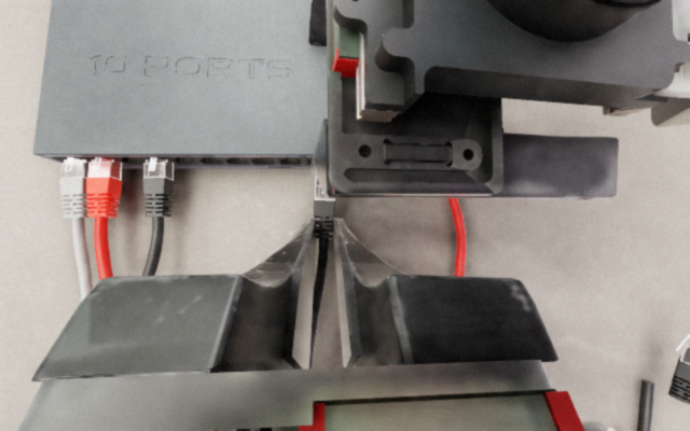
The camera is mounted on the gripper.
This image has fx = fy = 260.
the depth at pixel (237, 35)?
14.8 cm

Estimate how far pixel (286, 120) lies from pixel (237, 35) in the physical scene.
5.8 cm

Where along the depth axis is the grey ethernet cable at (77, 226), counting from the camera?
14.1 cm

